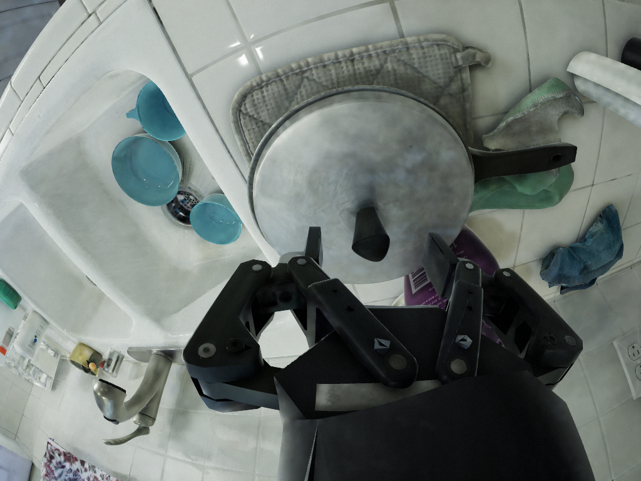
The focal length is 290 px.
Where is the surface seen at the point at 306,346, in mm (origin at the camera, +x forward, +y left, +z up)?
(480, 25, -186)

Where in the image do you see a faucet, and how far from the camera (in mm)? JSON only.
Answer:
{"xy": [160, 364], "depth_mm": 516}

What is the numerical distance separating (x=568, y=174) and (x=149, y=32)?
0.43 meters

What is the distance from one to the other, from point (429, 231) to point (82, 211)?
1.854ft

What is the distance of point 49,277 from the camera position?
57.1 cm

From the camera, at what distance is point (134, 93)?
0.36 metres

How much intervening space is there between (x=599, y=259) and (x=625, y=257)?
0.618 ft

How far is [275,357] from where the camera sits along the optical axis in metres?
0.52

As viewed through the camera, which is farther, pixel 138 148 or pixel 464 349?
pixel 138 148

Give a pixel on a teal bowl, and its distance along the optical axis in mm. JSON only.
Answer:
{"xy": [154, 174], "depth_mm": 476}

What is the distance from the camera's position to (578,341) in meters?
0.07

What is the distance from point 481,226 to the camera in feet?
0.95

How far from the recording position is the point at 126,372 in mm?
618

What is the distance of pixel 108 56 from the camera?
169mm

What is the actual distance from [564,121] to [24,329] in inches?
46.86

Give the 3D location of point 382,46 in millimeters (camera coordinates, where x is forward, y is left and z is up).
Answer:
(169, -44, 138)

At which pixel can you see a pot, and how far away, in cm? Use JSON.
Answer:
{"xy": [534, 161], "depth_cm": 17.4}

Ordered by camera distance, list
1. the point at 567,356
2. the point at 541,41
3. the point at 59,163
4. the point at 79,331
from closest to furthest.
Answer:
the point at 567,356 < the point at 541,41 < the point at 59,163 < the point at 79,331

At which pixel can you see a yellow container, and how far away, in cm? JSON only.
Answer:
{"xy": [93, 359], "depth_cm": 60.8}

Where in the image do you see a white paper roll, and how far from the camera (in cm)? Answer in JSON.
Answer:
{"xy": [604, 82], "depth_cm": 12.1}

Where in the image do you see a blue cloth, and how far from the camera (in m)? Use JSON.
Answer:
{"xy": [601, 238], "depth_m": 0.254}

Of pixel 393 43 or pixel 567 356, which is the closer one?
pixel 567 356

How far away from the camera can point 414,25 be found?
16.4 cm
